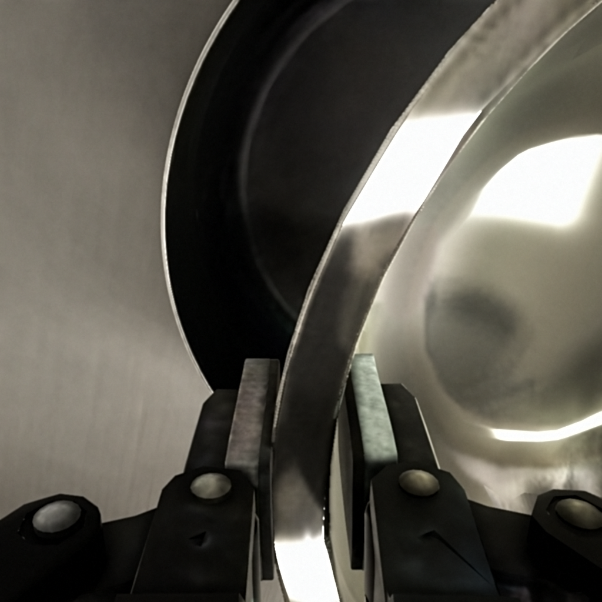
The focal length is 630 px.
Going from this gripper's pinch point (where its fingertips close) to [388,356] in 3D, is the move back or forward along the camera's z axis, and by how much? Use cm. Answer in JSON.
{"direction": "forward", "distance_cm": 4.6}

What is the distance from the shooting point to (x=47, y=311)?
333mm

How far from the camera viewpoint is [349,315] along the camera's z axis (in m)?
0.087

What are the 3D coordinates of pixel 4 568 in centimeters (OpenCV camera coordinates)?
(-3.3, 3.0, 7.0)

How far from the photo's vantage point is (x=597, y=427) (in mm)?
202

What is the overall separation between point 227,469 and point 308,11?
0.246 meters

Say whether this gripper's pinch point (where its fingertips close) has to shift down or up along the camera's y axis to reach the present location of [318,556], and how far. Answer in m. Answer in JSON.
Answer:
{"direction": "down", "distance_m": 0.022}

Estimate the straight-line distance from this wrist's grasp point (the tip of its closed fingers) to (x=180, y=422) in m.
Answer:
0.247

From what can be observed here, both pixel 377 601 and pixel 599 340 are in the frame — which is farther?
pixel 599 340

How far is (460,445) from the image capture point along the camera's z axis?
0.626 ft

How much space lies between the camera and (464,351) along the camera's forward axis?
0.600 feet

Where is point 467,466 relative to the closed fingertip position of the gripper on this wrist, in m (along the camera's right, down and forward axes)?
(0.049, 0.031, 0.064)

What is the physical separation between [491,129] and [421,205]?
0.084m

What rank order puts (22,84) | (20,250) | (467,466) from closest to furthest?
(467,466)
(22,84)
(20,250)

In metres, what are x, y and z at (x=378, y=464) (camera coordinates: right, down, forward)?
(0.011, 0.023, 0.090)

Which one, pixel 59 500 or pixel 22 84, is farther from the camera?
pixel 22 84

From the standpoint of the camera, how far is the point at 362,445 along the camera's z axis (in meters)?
0.092

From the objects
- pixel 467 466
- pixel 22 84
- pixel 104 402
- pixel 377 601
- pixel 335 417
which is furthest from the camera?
pixel 104 402

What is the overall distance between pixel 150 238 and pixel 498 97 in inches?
10.28

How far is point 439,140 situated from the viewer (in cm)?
8.1

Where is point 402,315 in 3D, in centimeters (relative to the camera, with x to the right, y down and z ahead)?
(2.8, 0.4, 17.3)

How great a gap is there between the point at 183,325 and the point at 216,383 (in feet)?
0.093

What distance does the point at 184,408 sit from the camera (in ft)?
1.165

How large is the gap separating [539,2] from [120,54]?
0.253 m

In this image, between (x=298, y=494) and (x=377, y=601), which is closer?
(x=377, y=601)

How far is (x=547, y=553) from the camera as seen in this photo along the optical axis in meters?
0.074

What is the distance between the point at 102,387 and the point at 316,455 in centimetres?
28.0
